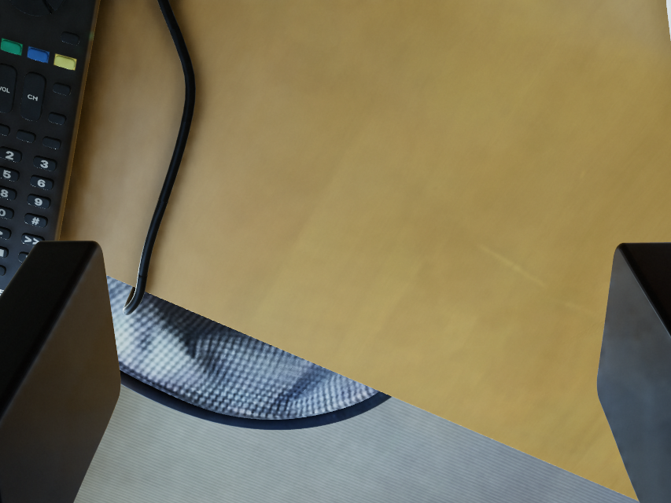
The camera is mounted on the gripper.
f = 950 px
i need the depth for the spot at pixel <459, 144>
Reply in plain English.
From where the picture was taken, the spot at pixel <459, 144> is about 43.4 cm away.

What depth does the camera see the spot at pixel <237, 218> at? Reply in plain English.
Along the camera's viewing axis, the spot at pixel <237, 218> is 45.8 cm out.

What's the camera's distance to the spot at pixel <502, 176>? Reply in plain English.
From where the picture was taken, the spot at pixel <502, 176> is about 44.2 cm away.

Quick one: depth of the spot at pixel <436, 312>? Reply in plain English.
Relative to the camera, the spot at pixel <436, 312> sits at a depth of 48.1 cm.

I'd like to know the distance between the spot at pixel <204, 115> and the spot at pixel <502, 176>. Reply in plain English.
Going straight from the spot at pixel <204, 115> to the spot at pixel <502, 176> covers 14.0 cm.

The spot at pixel <269, 369>: how much farther than the spot at pixel <4, 394>? Reply in plain English.
With the spot at pixel <4, 394> set to zero depth, the spot at pixel <269, 369> sits at 83.8 cm.

